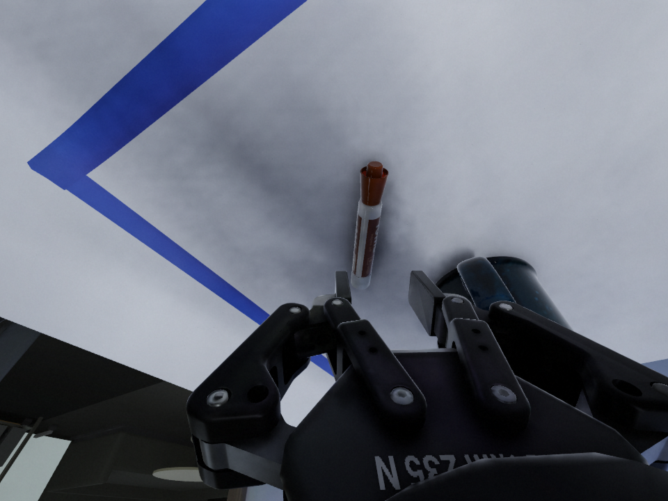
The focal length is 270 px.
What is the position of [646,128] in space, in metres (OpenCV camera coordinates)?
(0.202, -0.079, 0.177)

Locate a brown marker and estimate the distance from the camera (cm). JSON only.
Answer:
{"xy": [362, 233], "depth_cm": 20.9}

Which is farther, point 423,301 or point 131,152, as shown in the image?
point 131,152

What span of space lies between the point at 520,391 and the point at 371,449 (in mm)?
40

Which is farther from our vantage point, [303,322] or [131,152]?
[131,152]

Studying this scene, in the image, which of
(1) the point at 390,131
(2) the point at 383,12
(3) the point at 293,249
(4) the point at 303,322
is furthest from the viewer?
(3) the point at 293,249

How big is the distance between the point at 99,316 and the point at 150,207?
0.192 meters

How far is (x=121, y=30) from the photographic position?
5.35 inches

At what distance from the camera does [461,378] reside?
82 millimetres

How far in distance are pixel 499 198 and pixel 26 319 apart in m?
0.502

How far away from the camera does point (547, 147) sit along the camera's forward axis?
0.604 ft

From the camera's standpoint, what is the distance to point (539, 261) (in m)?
0.262

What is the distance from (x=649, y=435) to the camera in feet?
0.236

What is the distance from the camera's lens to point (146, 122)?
0.166 meters

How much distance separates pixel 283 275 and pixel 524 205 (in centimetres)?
21.4

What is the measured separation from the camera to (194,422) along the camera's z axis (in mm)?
68

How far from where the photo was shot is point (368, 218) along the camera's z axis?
19.8cm

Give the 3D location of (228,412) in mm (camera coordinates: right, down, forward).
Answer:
(-27, 41, 68)
